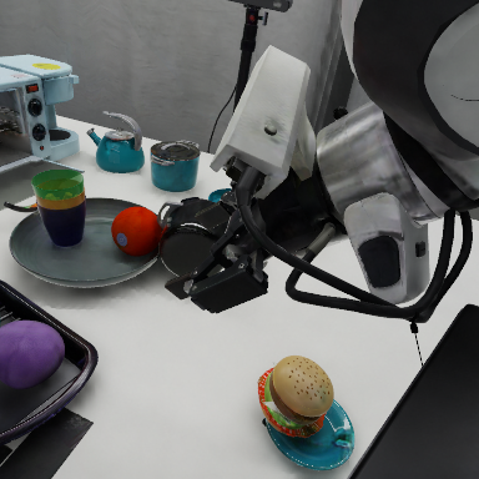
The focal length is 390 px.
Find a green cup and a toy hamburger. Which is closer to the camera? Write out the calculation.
Green cup: at (43, 186), depth ≈ 63.2 cm
Toy hamburger: at (283, 406), depth ≈ 39.2 cm
Depths: 39.2 < 63.2
Closer: toy hamburger
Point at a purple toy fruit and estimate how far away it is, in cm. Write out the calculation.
Position in the image: (39, 348)
Opposite edges: (0, 328), (49, 377)
Size in pixels = sqrt((49 - 0)^2 + (377 - 328)^2) = 69 px
Actual size ≈ 7.8 cm
Distance = focal length * actual size / size in pixels = 390 * 7.8 / 69 = 44.1 cm
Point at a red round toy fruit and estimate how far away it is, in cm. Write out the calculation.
Position in the image: (131, 233)
Opposite edges: (126, 209), (147, 253)
Size in pixels = sqrt((147 - 126)^2 + (253 - 209)^2) = 49 px
Actual size ≈ 8.0 cm
Distance = focal length * actual size / size in pixels = 390 * 8.0 / 49 = 63.7 cm
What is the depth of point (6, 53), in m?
1.610
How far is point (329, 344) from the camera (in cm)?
54.1
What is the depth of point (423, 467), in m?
0.123
